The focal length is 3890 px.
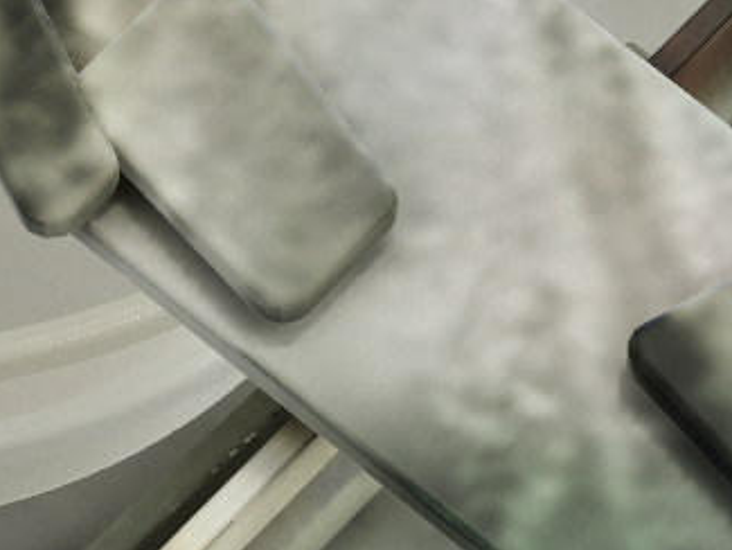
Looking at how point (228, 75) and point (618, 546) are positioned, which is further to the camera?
point (228, 75)

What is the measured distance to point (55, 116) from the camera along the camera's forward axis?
0.673m

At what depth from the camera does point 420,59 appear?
68.9 cm

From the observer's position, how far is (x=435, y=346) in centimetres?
65.6

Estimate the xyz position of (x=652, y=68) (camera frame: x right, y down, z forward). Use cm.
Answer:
(5.1, -3.6, 68.7)

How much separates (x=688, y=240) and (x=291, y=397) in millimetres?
75

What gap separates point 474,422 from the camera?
64.8cm

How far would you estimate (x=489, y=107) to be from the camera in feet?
2.241

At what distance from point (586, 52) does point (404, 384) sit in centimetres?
7.6

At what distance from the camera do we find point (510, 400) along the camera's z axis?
65.0 centimetres

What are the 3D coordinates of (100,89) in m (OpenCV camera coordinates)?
(-0.046, -0.032, 0.676)

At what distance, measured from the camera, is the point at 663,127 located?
68.0 cm

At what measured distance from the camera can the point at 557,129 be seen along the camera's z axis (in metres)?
0.680

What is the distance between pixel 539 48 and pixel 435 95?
21mm

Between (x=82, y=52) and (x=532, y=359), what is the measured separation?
101mm

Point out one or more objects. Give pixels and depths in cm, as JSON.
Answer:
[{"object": "marbled flat slab", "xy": [305, 120], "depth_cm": 67.3}]
